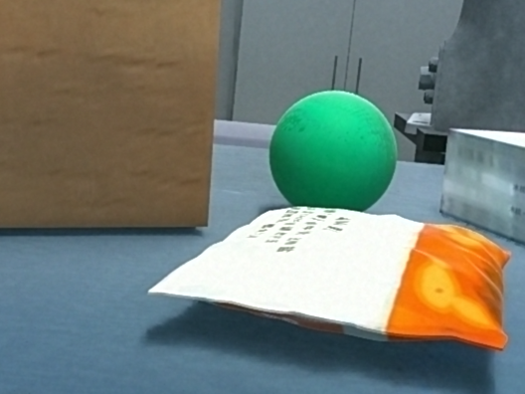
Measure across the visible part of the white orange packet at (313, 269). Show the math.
Real span ≈ 9.5 cm
Endpoints: (194, 257), (503, 290)
Span in the image = sqrt((503 - 194)^2 + (290 - 257)^2) = 311 px
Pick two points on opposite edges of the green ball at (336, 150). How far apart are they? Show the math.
Real span ≈ 6.1 cm
Endpoints: (270, 144), (396, 156)
Span in the image = sqrt((396 - 270)^2 + (156 - 144)^2) = 127 px
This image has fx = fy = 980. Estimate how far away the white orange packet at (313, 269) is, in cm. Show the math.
Distance = focal length * real span / span in the image = 980 * 9.5 / 311 = 29.9 cm
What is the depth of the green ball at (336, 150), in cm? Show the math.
Distance = focal length * real span / span in the image = 980 * 6.1 / 127 = 47.1 cm
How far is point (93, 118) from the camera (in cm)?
38.9
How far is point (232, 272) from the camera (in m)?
0.292
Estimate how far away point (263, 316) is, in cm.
30.5
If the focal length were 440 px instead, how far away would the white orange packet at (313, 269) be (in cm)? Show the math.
Distance = focal length * real span / span in the image = 440 * 9.5 / 311 = 13.4 cm
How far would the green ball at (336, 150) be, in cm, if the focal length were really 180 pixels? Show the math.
Distance = focal length * real span / span in the image = 180 * 6.1 / 127 = 8.6 cm
